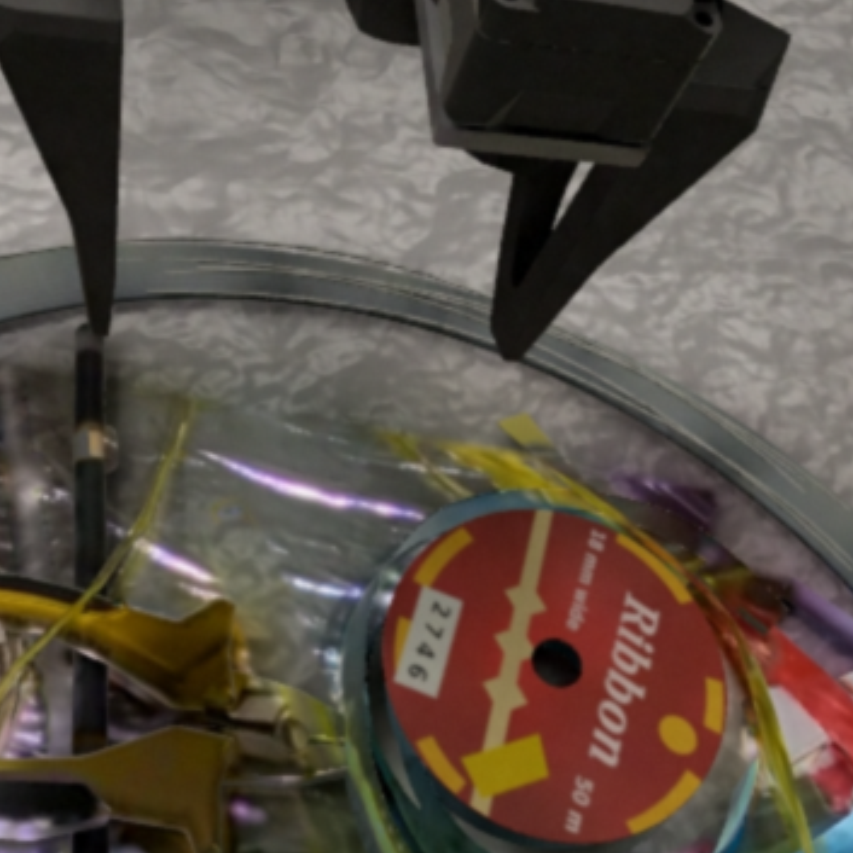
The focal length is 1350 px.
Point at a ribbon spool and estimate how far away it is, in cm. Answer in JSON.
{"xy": [540, 612], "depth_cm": 30.6}
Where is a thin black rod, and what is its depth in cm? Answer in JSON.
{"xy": [88, 450], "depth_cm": 33.3}
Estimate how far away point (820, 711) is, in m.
0.339
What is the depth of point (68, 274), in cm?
36.6
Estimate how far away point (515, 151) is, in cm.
15.1
